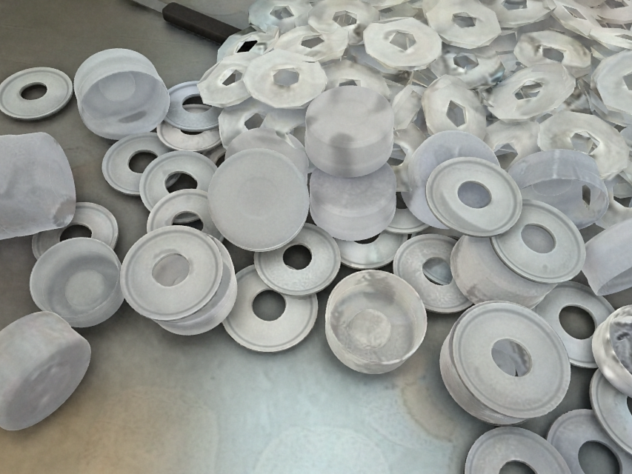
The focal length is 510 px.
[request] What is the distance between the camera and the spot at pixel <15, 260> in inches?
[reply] 11.9 in
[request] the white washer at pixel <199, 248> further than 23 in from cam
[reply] No
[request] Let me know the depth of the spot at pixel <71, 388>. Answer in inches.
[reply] 10.1 in
